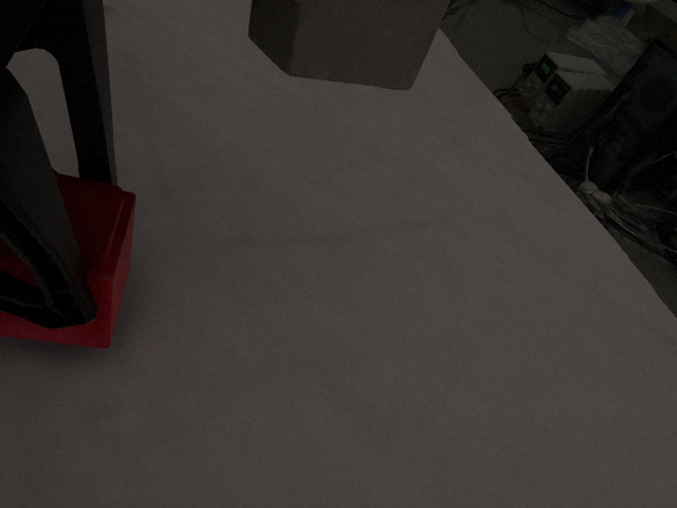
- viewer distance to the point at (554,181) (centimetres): 32.6
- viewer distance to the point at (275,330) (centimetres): 19.7
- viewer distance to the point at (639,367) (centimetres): 24.8
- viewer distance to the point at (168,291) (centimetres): 19.3
